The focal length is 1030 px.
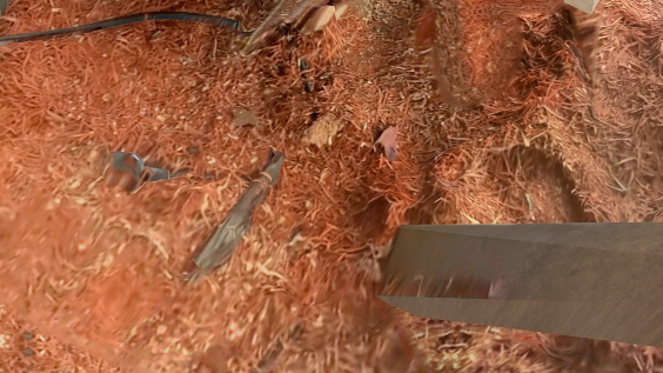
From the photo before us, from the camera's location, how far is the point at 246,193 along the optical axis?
4.781 ft

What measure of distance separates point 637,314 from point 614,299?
27 mm

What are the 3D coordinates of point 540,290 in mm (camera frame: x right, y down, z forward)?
(231, 115, 1148)

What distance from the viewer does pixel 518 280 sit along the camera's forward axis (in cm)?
118.1

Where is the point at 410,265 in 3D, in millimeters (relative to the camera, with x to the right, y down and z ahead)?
(104, 103, 1359)

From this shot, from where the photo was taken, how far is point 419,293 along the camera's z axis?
1325 mm

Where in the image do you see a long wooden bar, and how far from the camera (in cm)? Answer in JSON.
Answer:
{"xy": [591, 268], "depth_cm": 109.5}

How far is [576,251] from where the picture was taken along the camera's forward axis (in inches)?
44.17

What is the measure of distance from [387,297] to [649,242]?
16.41 inches

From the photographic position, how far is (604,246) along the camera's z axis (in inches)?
43.16

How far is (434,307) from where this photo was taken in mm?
1321

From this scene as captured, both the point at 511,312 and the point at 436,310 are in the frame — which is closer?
the point at 511,312

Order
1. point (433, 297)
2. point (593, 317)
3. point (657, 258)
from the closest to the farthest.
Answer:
point (657, 258) < point (593, 317) < point (433, 297)

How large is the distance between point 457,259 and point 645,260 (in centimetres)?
29.2

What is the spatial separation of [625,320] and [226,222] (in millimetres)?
583

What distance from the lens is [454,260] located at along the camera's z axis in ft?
4.227

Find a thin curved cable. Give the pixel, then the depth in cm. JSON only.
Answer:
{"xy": [221, 22], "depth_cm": 160.8}

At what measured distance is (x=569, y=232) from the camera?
1.167m

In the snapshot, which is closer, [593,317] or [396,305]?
[593,317]
